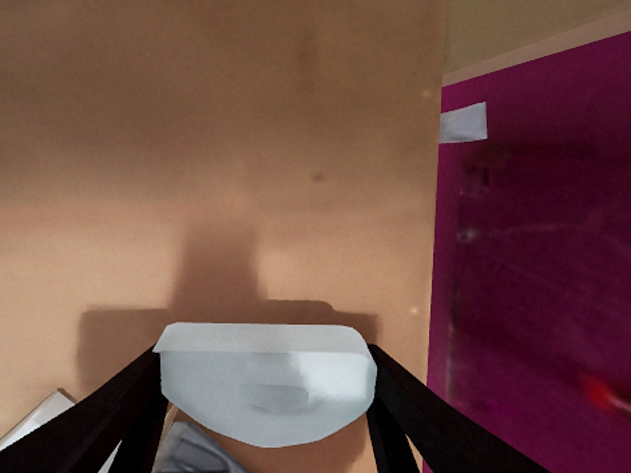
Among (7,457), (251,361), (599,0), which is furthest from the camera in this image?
(251,361)

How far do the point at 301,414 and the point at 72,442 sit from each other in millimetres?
61

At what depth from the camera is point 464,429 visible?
0.220ft

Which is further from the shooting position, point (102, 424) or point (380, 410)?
point (380, 410)

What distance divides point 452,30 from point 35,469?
149 millimetres

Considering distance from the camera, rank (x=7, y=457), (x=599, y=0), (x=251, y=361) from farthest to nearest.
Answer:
(x=251, y=361) > (x=599, y=0) > (x=7, y=457)

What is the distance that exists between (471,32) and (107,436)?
13.8 cm

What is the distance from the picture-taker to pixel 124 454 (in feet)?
0.25

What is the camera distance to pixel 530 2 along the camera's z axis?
8.4 centimetres

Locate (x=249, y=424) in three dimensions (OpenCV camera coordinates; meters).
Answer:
(-0.021, 0.055, 0.095)

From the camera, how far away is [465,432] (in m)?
0.07

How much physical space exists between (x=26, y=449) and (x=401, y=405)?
2.90 inches

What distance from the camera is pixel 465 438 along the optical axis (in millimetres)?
64

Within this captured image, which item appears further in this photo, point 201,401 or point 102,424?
point 201,401

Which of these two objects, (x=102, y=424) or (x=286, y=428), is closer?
(x=102, y=424)

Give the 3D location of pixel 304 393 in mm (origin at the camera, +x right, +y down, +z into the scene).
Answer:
(-5, 47, 99)

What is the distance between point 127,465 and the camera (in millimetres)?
76

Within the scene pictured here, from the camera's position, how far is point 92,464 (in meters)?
0.05

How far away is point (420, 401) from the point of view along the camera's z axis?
0.246 ft

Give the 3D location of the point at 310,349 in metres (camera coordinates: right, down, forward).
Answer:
(-0.003, 0.031, 0.092)

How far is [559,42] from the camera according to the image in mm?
87

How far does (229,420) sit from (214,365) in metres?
0.02

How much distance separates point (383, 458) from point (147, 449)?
0.06 metres
